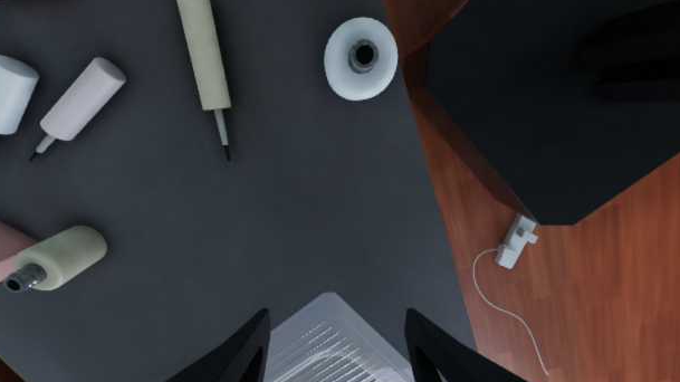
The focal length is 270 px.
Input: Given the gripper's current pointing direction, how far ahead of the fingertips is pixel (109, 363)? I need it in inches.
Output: The forward distance from the fingertips along the gripper's axis to pixel (109, 363) is 3.3 in.
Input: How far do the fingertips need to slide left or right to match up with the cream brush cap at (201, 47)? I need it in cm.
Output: Seen from the wrist camera, the cream brush cap at (201, 47) is offset from the fingertips by 7.0 cm to the left.
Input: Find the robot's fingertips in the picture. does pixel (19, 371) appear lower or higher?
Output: Pixel (19, 371) is lower in the picture.
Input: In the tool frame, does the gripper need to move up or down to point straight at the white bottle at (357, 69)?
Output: For pointing at the white bottle at (357, 69), the required vertical shift in the gripper's frame is up.
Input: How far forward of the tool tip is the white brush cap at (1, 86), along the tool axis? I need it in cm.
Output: To be level with the white brush cap at (1, 86), the gripper must still advance 6.4 cm.
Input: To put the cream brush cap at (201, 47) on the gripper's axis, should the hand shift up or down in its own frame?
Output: In the tool frame, the vertical direction toward the cream brush cap at (201, 47) is up.
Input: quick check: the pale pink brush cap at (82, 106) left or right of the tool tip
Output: To line up with the pale pink brush cap at (82, 106), the gripper must shift left.
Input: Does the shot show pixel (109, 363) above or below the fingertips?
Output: Pixel (109, 363) appears below the fingertips in the shot.
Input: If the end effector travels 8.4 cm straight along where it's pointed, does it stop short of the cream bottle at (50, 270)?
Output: No.
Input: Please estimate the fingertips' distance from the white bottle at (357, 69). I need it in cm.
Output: The white bottle at (357, 69) lies roughly 11.1 cm from the fingertips.
